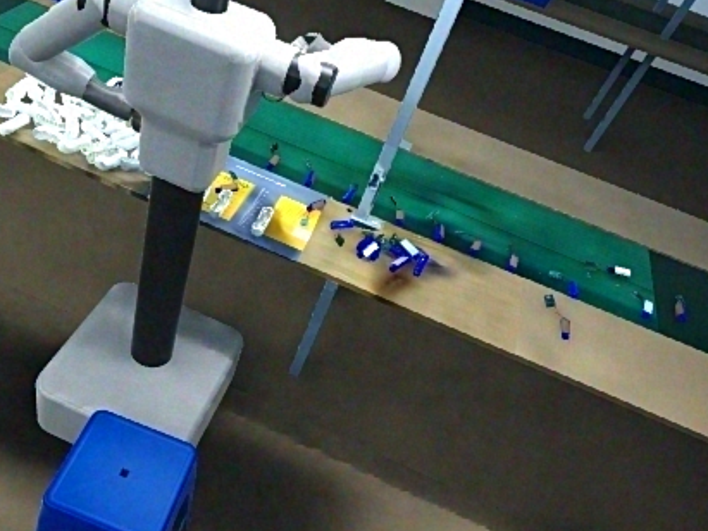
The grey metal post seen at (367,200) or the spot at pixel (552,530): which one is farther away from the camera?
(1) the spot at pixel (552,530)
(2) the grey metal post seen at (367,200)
1
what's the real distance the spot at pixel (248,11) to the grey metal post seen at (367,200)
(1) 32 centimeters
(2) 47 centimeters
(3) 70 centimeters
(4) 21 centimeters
3
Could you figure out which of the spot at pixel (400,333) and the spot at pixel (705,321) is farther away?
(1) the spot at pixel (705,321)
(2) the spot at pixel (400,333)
2
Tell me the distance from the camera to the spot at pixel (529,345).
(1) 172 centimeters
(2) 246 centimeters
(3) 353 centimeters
1
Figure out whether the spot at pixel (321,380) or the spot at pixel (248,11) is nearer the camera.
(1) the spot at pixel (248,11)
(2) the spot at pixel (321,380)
1
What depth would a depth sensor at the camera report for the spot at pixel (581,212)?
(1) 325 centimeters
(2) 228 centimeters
2
